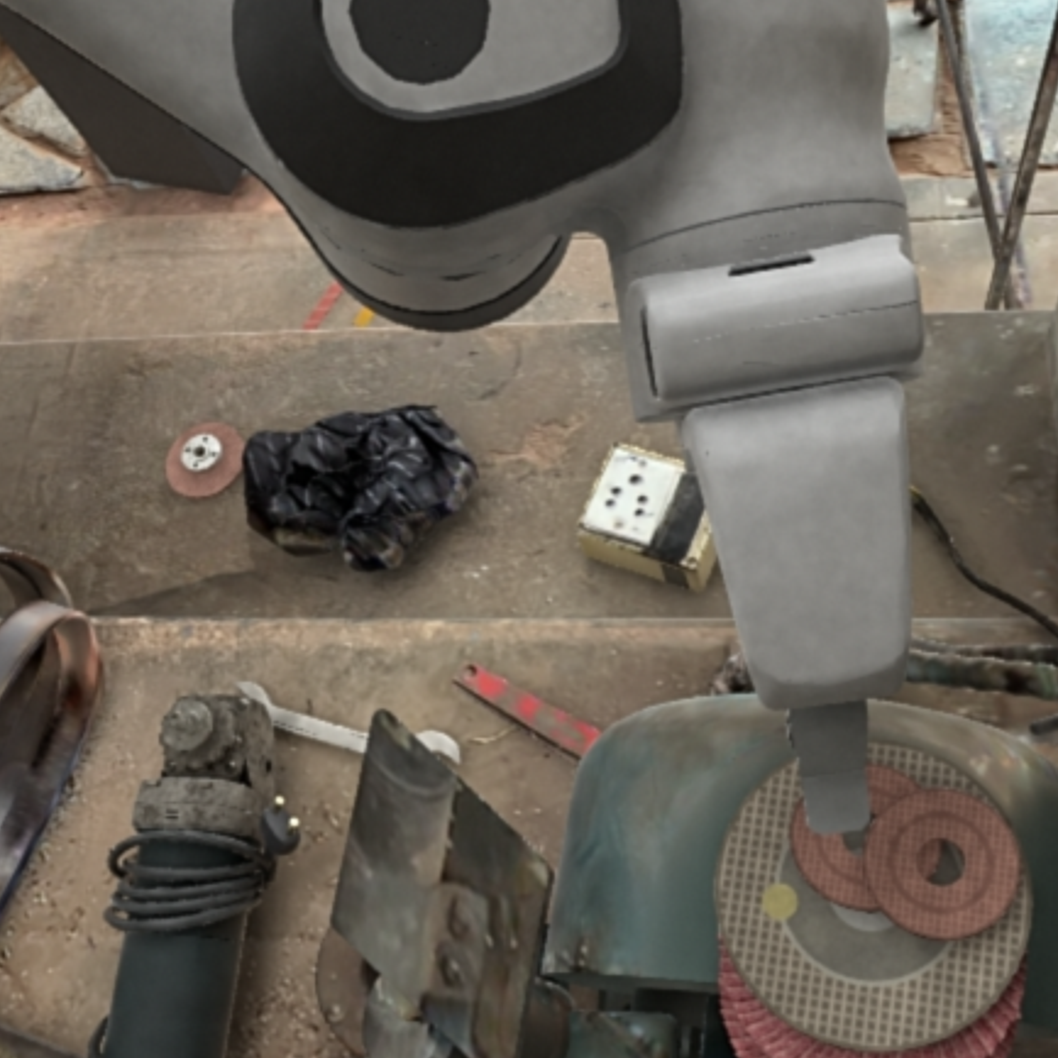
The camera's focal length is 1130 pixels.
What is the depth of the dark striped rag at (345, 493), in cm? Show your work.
Physical size ≈ 16.1 cm
Opposite edges: (244, 505), (478, 478)
Apparent size = √((478 − 244)² + (505 − 478)²) = 236 px
Depth = focal length × physical size / apparent size = 1130 × 16.1 / 236 = 77.1 cm
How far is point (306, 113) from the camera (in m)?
0.273
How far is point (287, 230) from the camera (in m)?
1.099
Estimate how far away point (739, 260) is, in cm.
29.6
